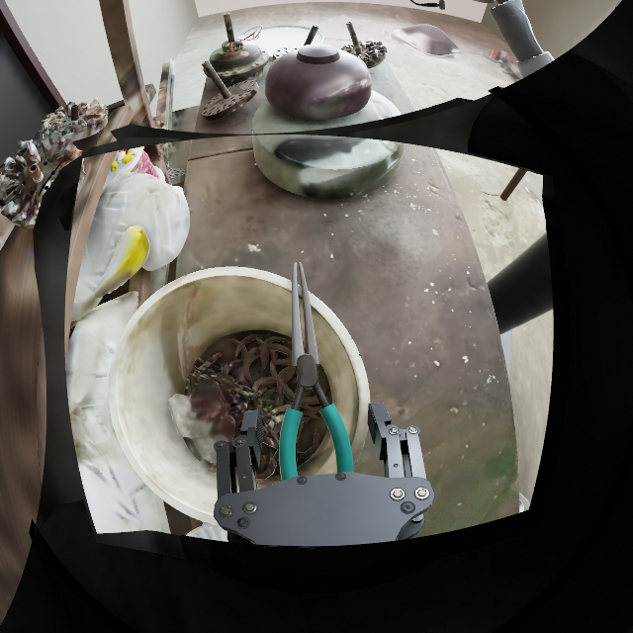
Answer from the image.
Find the real distance, not the image one, between the jagged round disc at [370, 47] and the brown slotted disc at [224, 99].
A) 2403 mm B) 1322 mm C) 400 mm D) 727 mm
=> C)
Compare point [461, 308] with the jagged round disc at [370, 47]: which one is closer to the camera?
A) the jagged round disc at [370, 47] B) point [461, 308]
=> B)
For this image, determine the depth of the purple rounded shell at [327, 79].
A) 369 mm B) 99 mm C) 51 mm D) 191 mm
=> A)
How much is the distance from the purple rounded shell at [327, 79] to the needle nose pliers at [332, 415]?
A) 454 mm B) 970 mm C) 213 mm
=> A)
